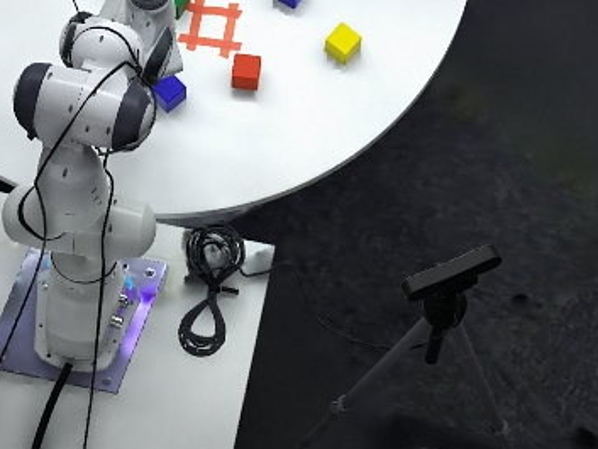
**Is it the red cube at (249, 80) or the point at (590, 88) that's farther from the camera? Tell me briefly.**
The point at (590, 88), I'd say.

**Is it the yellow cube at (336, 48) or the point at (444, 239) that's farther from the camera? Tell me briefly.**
The point at (444, 239), I'd say.

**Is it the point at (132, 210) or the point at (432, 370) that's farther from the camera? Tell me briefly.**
The point at (432, 370), I'd say.

